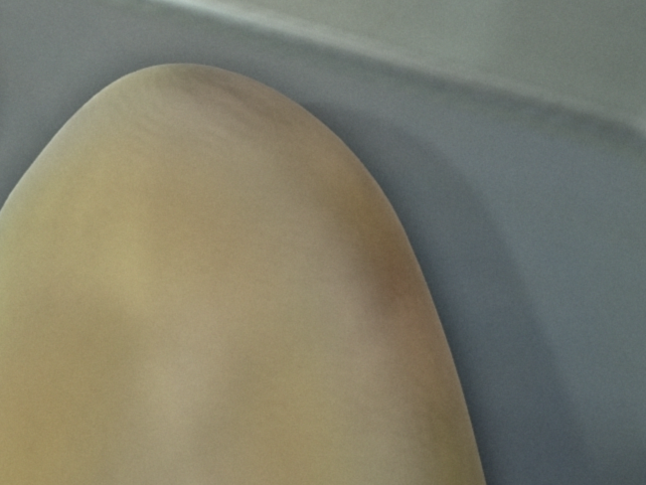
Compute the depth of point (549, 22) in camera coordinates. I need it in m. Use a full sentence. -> The camera sees point (549, 22) at a depth of 0.110 m.
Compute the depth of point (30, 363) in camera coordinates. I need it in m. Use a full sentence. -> The camera sees point (30, 363) at a depth of 0.066 m.
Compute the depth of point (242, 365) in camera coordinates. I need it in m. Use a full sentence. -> The camera sees point (242, 365) at a depth of 0.066 m.
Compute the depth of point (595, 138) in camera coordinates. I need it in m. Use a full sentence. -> The camera sees point (595, 138) at a depth of 0.120 m.
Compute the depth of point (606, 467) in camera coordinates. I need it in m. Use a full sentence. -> The camera sees point (606, 467) at a depth of 0.101 m.
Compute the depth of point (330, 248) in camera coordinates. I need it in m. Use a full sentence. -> The camera sees point (330, 248) at a depth of 0.074 m.
